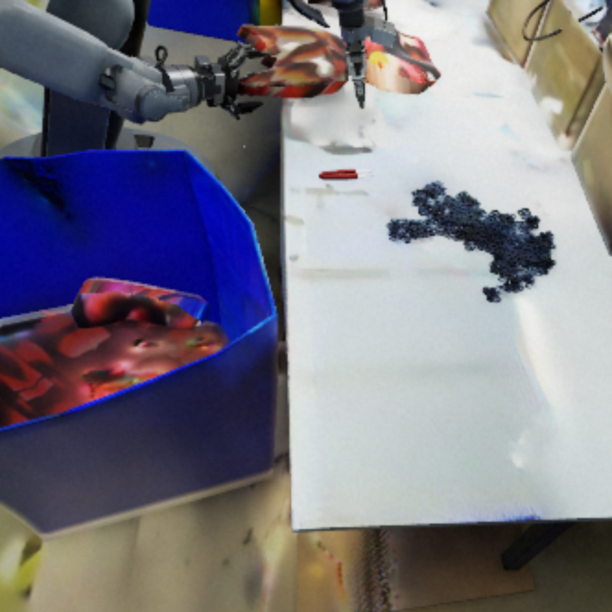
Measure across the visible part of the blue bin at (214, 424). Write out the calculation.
Real size ≈ 67.7 cm
Opposite edges: (5, 156), (108, 525)
Size in pixels = √((108 - 5)² + (525 - 156)²) = 383 px
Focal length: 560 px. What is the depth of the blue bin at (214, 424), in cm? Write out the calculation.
Distance from the camera = focal length · real size / size in pixels = 560 · 67.7 / 383 = 99.0 cm
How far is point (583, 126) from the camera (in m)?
1.13
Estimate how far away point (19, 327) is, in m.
0.99
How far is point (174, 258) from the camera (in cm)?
112.9
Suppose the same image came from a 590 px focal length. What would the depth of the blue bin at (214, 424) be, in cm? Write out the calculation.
Distance from the camera = focal length · real size / size in pixels = 590 · 67.7 / 383 = 104.3 cm
